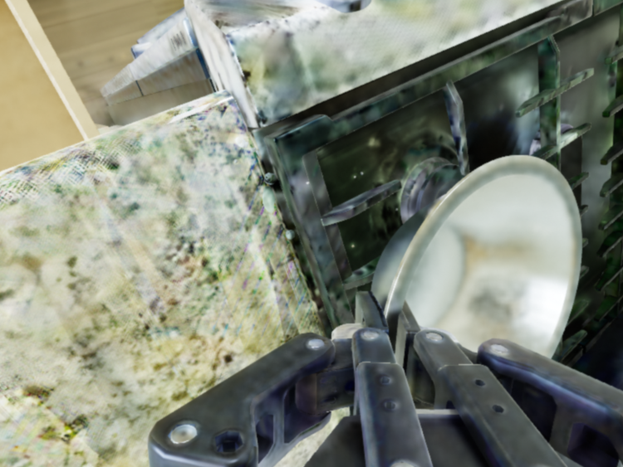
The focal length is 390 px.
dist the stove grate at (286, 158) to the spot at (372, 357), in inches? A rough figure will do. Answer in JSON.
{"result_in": 6}

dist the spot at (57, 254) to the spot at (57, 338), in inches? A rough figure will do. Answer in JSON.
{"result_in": 2}

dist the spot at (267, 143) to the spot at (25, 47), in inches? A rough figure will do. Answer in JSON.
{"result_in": 19}

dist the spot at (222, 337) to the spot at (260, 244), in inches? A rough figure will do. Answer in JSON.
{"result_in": 3}

